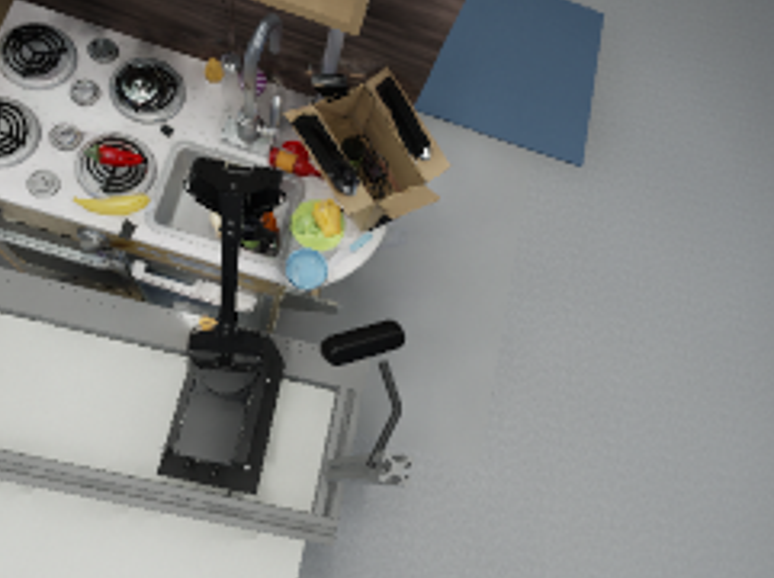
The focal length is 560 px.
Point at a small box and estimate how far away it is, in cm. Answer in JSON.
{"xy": [345, 120], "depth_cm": 109.8}
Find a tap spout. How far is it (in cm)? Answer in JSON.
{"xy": [268, 24], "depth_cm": 84.0}
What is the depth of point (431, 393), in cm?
158.2
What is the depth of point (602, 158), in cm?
188.3
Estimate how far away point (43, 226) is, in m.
1.043
